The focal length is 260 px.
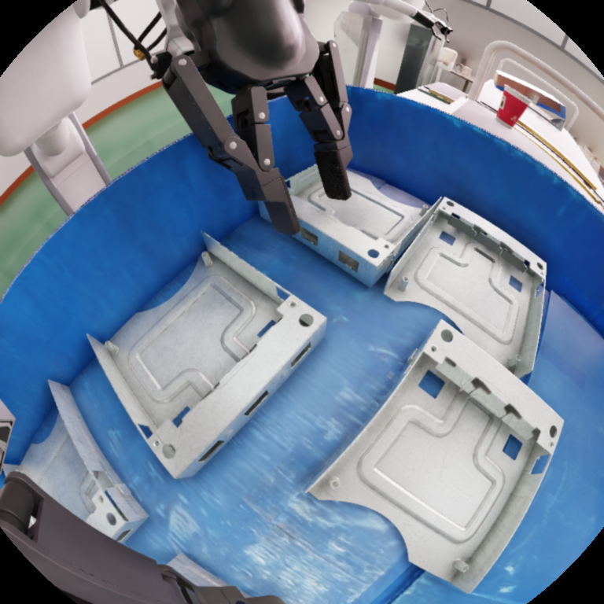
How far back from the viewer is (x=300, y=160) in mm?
222

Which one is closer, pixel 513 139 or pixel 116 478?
pixel 116 478

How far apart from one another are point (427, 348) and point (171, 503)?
0.545ft

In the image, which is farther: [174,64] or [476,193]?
[476,193]

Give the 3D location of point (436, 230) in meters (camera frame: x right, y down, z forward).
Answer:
(0.117, -0.062, 0.200)

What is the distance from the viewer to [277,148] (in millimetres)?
194

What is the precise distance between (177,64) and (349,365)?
18.1cm

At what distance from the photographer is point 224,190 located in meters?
0.180

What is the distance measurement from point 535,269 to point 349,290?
0.161 meters

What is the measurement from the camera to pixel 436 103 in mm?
994

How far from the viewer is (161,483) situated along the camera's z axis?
108 millimetres

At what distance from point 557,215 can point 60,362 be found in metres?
0.407

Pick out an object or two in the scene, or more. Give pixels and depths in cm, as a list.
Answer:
- silver metal accessory [153, 353]: 14.9 cm
- red paper cup [510, 103]: 38.6 cm

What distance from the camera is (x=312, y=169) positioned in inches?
8.72

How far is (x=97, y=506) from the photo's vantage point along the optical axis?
0.253 feet

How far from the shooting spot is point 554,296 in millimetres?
161

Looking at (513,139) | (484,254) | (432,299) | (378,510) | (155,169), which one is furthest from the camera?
(513,139)

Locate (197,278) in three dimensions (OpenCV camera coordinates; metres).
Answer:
(-0.076, -0.017, 0.179)
